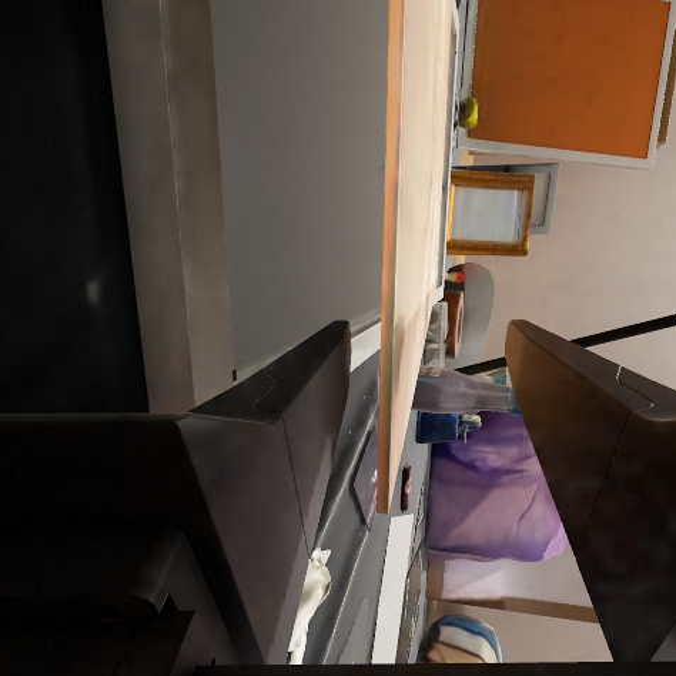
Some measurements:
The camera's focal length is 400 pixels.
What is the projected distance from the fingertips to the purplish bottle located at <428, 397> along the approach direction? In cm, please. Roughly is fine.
24 centimetres

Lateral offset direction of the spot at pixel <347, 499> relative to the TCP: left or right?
left

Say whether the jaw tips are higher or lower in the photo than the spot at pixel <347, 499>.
higher

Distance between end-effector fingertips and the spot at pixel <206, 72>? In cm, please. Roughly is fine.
11 centimetres

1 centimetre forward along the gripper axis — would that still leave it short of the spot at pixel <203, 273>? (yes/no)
yes

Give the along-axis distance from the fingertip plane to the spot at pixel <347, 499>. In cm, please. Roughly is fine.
15 centimetres

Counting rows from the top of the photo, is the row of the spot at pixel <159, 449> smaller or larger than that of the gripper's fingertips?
larger

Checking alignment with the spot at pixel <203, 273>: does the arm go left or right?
left

